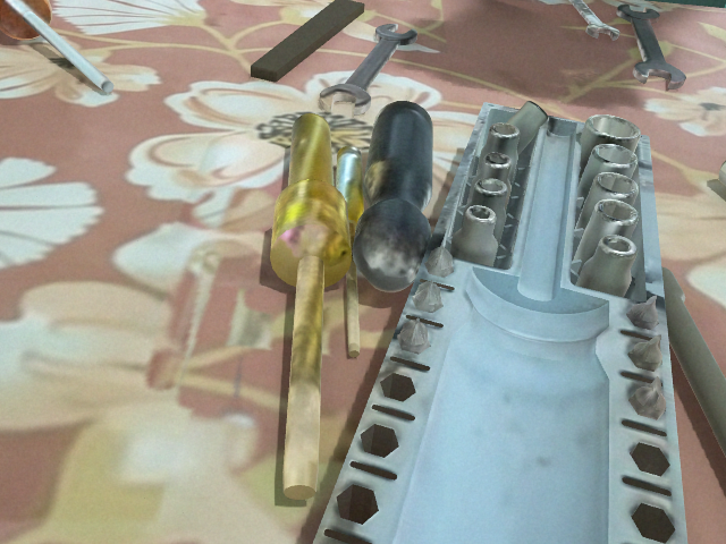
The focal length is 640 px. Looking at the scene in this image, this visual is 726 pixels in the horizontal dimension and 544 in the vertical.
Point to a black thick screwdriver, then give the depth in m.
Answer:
(402, 252), 0.165 m

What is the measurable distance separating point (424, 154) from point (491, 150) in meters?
0.021

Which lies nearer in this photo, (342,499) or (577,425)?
(342,499)

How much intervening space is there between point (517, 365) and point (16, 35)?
10.53 inches

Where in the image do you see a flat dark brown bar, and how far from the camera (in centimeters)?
(278, 66), 28.1 centimeters

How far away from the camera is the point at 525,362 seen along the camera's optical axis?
143 mm

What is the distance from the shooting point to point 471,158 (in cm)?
19.9

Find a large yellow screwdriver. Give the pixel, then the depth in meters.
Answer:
(301, 251), 0.166 meters

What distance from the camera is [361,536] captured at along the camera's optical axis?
102 millimetres

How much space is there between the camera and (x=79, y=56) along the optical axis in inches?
10.41

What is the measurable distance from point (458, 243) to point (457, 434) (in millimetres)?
53

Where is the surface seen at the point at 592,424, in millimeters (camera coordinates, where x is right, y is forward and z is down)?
(47, 128, 31)

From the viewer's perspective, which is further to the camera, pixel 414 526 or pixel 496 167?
pixel 496 167

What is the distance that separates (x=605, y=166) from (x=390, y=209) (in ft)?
0.226

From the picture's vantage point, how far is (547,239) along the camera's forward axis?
0.178 metres

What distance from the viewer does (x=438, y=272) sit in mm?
153

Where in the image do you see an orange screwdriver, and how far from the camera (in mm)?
(26,19), 281 mm

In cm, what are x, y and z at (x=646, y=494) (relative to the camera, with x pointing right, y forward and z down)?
(5.0, 11.1, 3.9)

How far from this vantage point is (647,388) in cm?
12.6

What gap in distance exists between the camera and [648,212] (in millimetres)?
183

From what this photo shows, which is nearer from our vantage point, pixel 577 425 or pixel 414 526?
pixel 414 526
